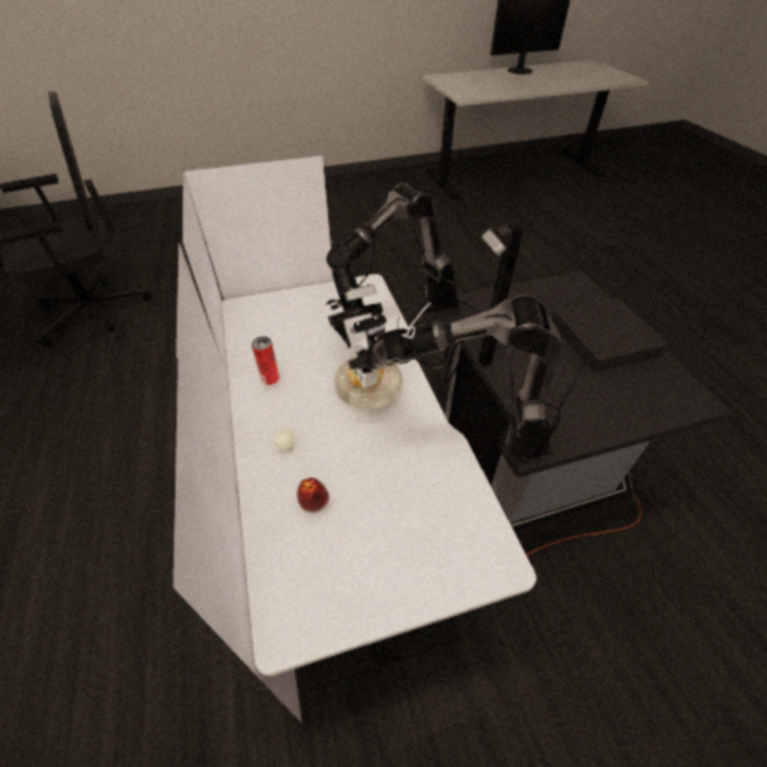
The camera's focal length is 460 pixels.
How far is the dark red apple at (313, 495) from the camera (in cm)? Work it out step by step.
True span ≈ 7.7 cm
Edges: (313, 478), (313, 511)
Span in pixels = 511 − 478 = 33 px
Depth = focal length × true span ÷ span in pixels = 460 × 7.7 ÷ 33 = 107.3 cm
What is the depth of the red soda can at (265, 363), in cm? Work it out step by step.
True span ≈ 14.6 cm
Edges: (259, 337), (271, 384)
Span in pixels = √((271 − 259)² + (384 − 337)²) = 49 px
Depth = focal length × true span ÷ span in pixels = 460 × 14.6 ÷ 49 = 137.1 cm
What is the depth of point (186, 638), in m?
1.579
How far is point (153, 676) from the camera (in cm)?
150.4
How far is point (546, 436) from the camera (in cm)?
110.3
